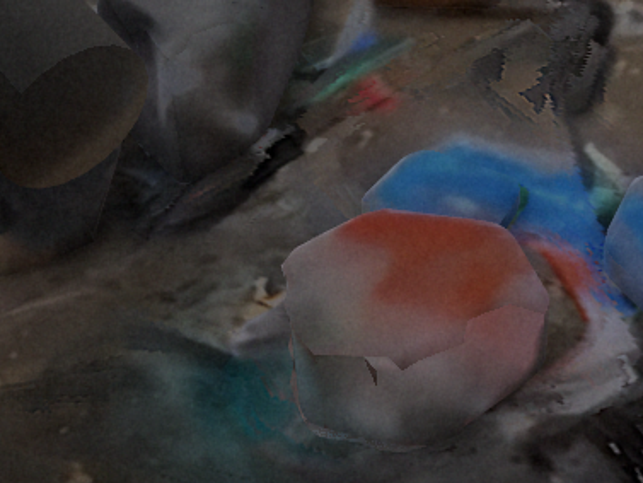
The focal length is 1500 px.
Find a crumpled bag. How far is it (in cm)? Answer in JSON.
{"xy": [401, 354], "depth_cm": 58.2}
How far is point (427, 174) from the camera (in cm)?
72.8
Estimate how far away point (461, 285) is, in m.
0.610
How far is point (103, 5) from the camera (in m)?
0.743
